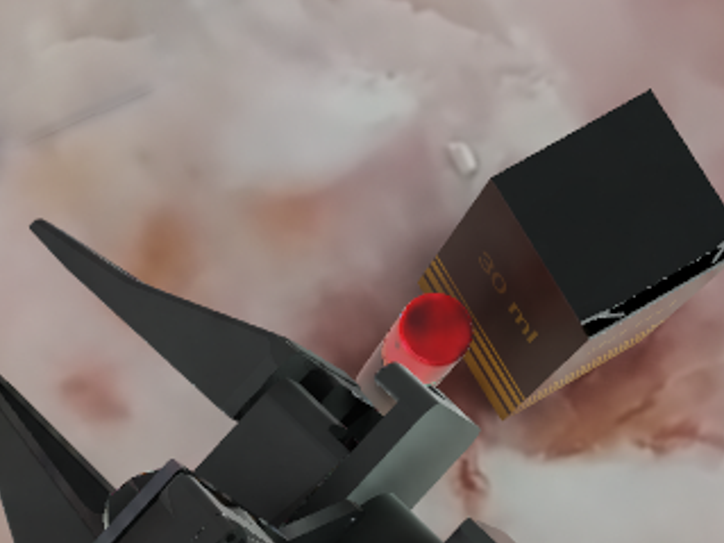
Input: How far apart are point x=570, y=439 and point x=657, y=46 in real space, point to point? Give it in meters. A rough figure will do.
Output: 0.12
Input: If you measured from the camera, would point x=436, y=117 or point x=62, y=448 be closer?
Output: point x=62, y=448
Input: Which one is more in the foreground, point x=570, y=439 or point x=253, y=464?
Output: point x=253, y=464
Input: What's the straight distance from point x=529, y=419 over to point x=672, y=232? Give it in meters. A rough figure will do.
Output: 0.11
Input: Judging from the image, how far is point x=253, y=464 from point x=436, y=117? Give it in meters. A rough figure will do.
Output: 0.22
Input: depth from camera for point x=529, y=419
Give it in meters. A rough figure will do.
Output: 0.70
